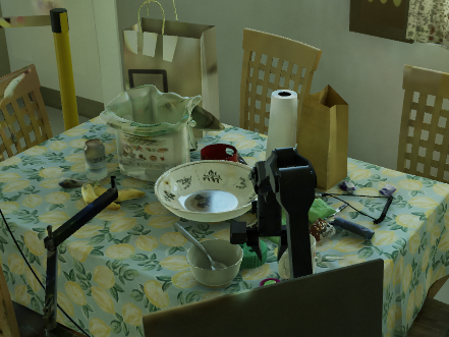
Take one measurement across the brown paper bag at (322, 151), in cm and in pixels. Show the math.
Actual size ≈ 31.5 cm
Edges: (322, 89), (322, 190)
Size in pixels = 190 - 89 = 101 px
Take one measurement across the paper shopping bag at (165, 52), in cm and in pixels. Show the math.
Actual size ≈ 32.8 cm
Edges: (124, 54), (216, 50)
Size in pixels = √((216 - 124)² + (54 - 50)²) = 92 px
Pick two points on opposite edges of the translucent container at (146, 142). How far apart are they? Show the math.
Actual size ≈ 31.9 cm
Edges: (118, 157), (196, 95)
Size in pixels = √((196 - 118)² + (157 - 95)²) = 100 px
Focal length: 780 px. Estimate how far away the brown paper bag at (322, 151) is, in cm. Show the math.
Depth = focal length × actual size / size in pixels = 780 × 31.5 / 101 = 243.3 cm
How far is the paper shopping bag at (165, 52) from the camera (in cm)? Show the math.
Depth = focal length × actual size / size in pixels = 780 × 32.8 / 92 = 278.1 cm
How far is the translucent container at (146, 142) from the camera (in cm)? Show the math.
Depth = focal length × actual size / size in pixels = 780 × 31.9 / 100 = 248.8 cm
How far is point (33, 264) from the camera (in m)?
2.250
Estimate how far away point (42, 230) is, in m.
2.205
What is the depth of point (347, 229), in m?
2.182
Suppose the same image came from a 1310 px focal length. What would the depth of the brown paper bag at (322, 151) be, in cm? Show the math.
Depth = focal length × actual size / size in pixels = 1310 × 31.5 / 101 = 408.6 cm
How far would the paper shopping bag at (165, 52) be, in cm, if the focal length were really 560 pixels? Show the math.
Depth = focal length × actual size / size in pixels = 560 × 32.8 / 92 = 199.7 cm
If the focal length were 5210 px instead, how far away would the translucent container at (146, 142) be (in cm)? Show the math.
Depth = focal length × actual size / size in pixels = 5210 × 31.9 / 100 = 1662.0 cm
